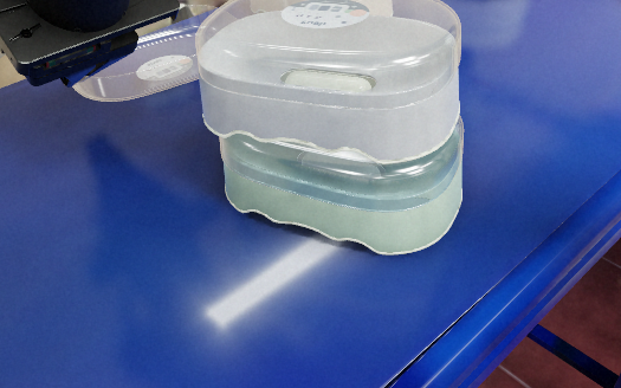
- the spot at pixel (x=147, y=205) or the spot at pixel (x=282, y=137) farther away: the spot at pixel (x=147, y=205)
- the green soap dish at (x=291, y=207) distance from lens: 31.5 centimetres
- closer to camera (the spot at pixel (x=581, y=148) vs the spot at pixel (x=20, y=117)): the spot at pixel (x=581, y=148)
